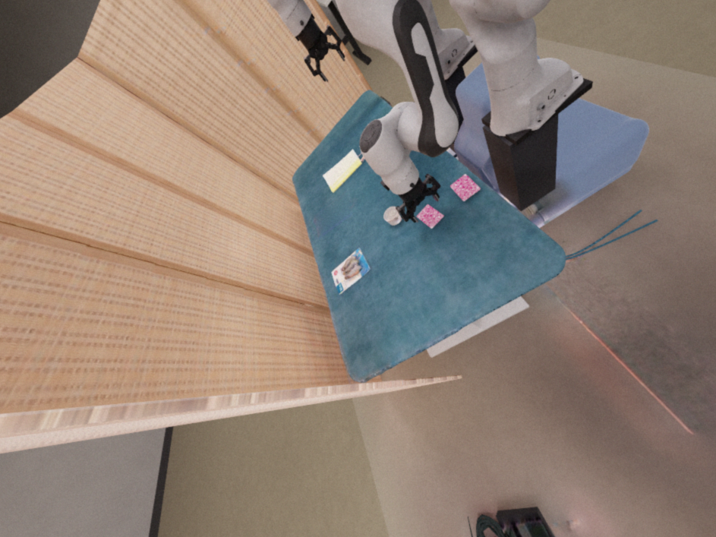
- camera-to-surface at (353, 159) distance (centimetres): 118.2
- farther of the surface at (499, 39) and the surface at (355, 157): surface at (355, 157)
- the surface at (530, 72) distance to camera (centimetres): 56.5
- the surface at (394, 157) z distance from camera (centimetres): 53.8
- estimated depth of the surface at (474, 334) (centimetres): 121.8
